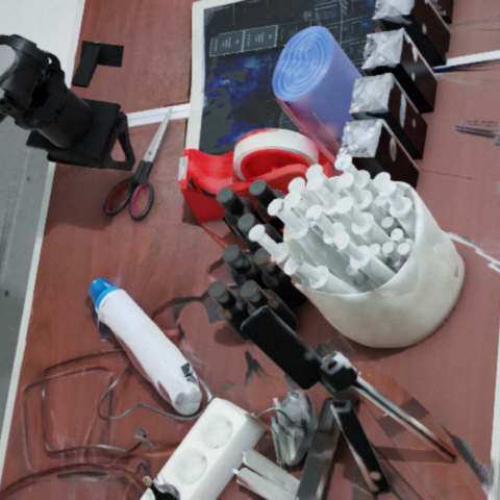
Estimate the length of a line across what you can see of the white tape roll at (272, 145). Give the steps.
Real size ≈ 14.0 cm
Edges: (194, 165), (314, 143)
Apparent size = sqrt((314 - 194)^2 + (165 - 143)^2) = 122 px
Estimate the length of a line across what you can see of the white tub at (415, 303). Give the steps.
Real size ≈ 15.3 cm
Edges: (337, 329), (441, 229)
Apparent size = sqrt((441 - 337)^2 + (329 - 229)^2) = 144 px
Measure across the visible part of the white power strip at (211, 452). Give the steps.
Real size ≈ 11.2 cm
Edges: (180, 496), (243, 409)
Apparent size = sqrt((243 - 180)^2 + (496 - 409)^2) = 107 px
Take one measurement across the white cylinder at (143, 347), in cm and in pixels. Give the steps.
Real size ≈ 4.6 cm
Edges: (130, 360), (161, 331)
Apparent size = sqrt((161 - 130)^2 + (360 - 331)^2) = 42 px
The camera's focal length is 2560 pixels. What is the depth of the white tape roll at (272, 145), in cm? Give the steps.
Distance from the camera = focal length * real size / apparent size = 2560 * 14.0 / 122 = 293.8 cm
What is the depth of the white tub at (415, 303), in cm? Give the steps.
Distance from the camera = focal length * real size / apparent size = 2560 * 15.3 / 144 = 272.0 cm
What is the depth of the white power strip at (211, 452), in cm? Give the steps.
Distance from the camera = focal length * real size / apparent size = 2560 * 11.2 / 107 = 268.0 cm
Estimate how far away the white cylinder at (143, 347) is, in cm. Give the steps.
Distance from the camera = focal length * real size / apparent size = 2560 * 4.6 / 42 = 280.4 cm
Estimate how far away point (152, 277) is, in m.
2.844
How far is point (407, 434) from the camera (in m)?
2.592
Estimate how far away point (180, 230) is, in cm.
286.0
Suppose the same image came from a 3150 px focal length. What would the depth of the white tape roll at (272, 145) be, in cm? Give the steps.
Distance from the camera = focal length * real size / apparent size = 3150 * 14.0 / 122 = 361.5 cm
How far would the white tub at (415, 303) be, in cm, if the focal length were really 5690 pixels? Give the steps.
Distance from the camera = focal length * real size / apparent size = 5690 * 15.3 / 144 = 604.6 cm
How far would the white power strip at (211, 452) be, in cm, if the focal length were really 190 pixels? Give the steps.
Distance from the camera = focal length * real size / apparent size = 190 * 11.2 / 107 = 19.9 cm
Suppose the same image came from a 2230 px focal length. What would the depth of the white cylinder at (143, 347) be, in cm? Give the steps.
Distance from the camera = focal length * real size / apparent size = 2230 * 4.6 / 42 = 244.2 cm
